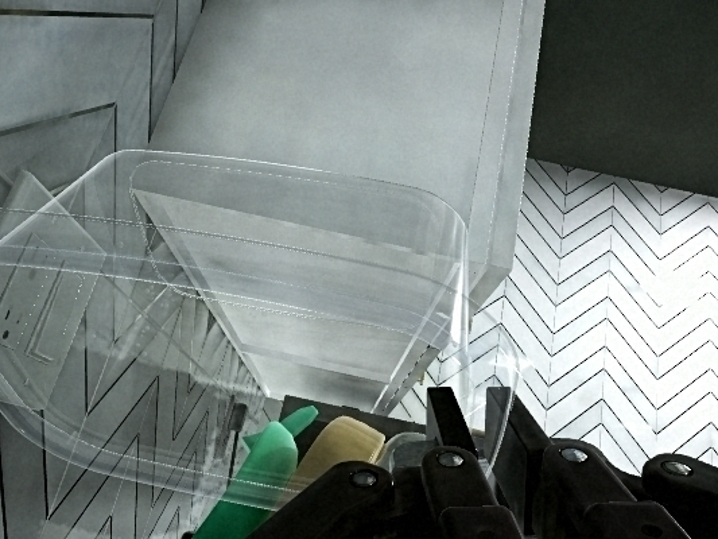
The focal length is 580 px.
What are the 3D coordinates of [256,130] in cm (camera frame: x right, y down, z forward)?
(-9.0, -12.2, 50.8)

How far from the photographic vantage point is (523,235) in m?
1.773

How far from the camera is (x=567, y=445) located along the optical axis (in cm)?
12.3

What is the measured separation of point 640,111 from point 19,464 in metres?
1.640

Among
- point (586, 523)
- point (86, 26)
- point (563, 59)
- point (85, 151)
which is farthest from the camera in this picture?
point (563, 59)

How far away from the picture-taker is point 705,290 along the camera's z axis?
5.704 ft

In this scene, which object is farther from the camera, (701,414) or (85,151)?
(701,414)

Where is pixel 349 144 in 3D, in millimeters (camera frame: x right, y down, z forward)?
(-8, -109, 508)

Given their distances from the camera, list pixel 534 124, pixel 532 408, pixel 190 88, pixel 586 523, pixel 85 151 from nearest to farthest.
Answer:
1. pixel 586 523
2. pixel 85 151
3. pixel 190 88
4. pixel 532 408
5. pixel 534 124

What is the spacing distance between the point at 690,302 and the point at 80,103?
1.794 metres

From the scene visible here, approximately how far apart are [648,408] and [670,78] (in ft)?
2.891

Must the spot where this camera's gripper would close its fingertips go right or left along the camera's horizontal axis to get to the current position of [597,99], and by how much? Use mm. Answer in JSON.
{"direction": "right", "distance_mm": 617}

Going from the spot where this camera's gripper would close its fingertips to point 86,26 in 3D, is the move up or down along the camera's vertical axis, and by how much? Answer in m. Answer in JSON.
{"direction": "up", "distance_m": 0.199}

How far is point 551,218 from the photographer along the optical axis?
179.8cm

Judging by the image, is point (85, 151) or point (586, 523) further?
point (85, 151)

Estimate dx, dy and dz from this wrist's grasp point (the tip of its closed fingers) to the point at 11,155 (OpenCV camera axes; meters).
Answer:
(-0.226, -0.107, 0.164)

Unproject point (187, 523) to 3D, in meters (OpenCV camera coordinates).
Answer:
(-0.284, 0.421, 0.963)

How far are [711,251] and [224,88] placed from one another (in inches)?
69.29

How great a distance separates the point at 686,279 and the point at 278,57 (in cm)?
163.2

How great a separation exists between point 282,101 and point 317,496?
0.461 m

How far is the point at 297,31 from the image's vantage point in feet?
1.803

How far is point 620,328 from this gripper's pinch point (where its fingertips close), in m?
1.690

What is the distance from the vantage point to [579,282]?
172.7cm

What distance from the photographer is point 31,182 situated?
341mm

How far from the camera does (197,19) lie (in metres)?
0.549

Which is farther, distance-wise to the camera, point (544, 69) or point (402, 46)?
point (544, 69)

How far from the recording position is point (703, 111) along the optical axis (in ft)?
4.990
